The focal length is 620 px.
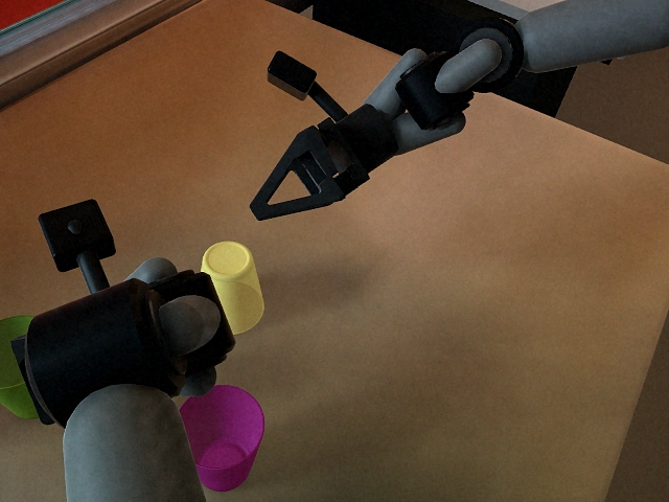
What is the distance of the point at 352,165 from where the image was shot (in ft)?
1.767

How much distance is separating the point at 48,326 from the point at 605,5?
47.4cm

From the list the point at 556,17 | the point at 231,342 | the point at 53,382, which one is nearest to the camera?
the point at 53,382

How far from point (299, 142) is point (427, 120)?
119 mm

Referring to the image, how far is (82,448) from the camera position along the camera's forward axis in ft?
0.868

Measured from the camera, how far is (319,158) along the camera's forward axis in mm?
523

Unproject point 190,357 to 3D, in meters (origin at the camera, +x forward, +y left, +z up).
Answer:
(0.343, 0.080, -0.059)

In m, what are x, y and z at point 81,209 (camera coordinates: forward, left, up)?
(0.448, 0.183, 0.030)

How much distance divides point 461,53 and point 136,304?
0.369m

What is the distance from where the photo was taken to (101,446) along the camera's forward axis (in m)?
0.261

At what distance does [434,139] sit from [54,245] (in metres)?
0.335

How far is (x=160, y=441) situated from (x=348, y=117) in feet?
1.245

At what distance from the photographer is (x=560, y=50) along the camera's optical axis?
1.715 ft

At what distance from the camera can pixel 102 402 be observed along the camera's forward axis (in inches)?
10.80

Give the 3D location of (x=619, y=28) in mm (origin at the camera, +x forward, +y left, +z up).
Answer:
(500, -230, 180)

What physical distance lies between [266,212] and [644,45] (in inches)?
13.49

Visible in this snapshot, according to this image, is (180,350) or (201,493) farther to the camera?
(180,350)

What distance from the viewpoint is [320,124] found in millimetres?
536

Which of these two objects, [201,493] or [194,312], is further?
[194,312]

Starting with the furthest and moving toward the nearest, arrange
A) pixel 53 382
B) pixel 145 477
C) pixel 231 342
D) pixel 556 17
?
pixel 556 17, pixel 231 342, pixel 53 382, pixel 145 477

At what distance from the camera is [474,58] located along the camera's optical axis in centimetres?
52.3

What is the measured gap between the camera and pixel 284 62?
559 mm

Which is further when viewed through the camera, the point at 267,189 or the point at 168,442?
the point at 267,189
